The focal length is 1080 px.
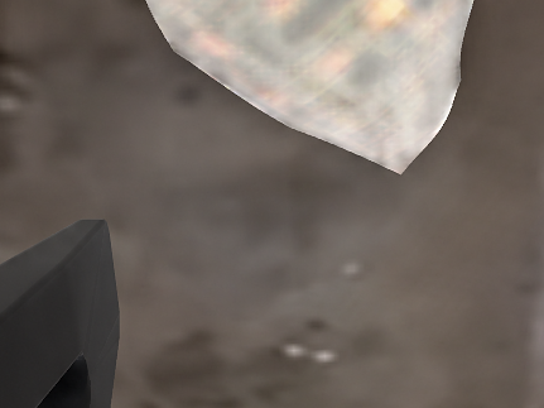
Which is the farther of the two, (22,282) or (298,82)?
(298,82)

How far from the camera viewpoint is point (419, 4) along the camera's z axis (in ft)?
0.398

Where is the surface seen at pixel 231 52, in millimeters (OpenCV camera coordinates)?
(-5, -18, 126)

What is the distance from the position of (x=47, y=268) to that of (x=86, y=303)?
0.011 meters

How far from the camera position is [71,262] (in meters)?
0.094

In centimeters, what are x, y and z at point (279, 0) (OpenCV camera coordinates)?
(0.1, -2.3, 12.0)

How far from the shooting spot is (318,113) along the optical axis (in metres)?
0.133

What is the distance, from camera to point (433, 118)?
0.135 metres

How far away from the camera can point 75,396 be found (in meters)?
0.101

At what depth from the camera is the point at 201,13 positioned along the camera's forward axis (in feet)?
0.399

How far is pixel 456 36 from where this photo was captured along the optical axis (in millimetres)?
126

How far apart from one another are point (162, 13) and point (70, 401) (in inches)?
1.80

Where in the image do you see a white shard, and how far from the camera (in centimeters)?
(367,60), 12.6 centimeters

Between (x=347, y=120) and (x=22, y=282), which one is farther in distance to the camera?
(x=347, y=120)

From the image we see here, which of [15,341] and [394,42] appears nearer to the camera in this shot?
[15,341]

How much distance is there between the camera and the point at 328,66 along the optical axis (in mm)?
127

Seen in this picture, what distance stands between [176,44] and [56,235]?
0.112 ft
